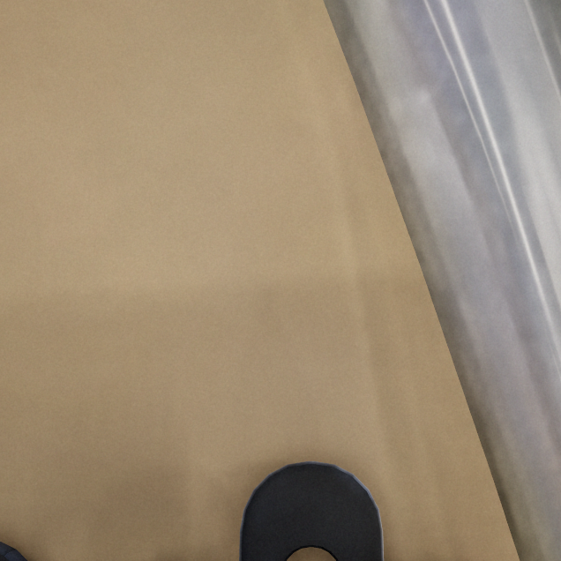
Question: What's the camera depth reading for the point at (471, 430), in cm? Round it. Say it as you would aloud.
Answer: twelve centimetres

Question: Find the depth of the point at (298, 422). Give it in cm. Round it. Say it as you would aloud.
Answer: twelve centimetres

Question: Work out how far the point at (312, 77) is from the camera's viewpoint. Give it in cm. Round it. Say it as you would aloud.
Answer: thirteen centimetres

